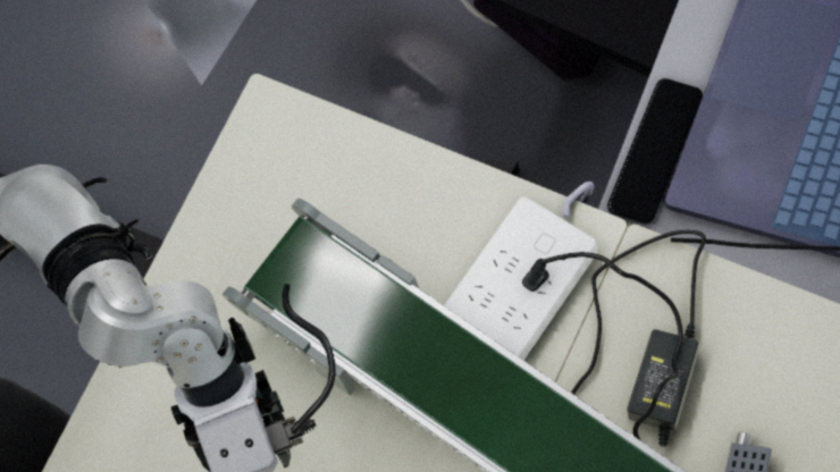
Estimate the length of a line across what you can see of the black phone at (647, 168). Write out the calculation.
Physical size ≈ 15.0 cm
Opposite edges: (628, 218), (682, 82)
Size in pixels = √((682 - 628)² + (218 - 82)²) = 146 px
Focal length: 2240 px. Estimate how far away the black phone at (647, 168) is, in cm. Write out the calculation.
Distance = focal length × physical size / size in pixels = 2240 × 15.0 / 146 = 230.1 cm
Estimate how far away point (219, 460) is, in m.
1.68
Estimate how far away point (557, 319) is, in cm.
203.1
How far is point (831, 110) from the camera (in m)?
2.18
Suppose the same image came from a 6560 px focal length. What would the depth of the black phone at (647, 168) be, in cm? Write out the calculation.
Distance = focal length × physical size / size in pixels = 6560 × 15.0 / 146 = 674.0 cm
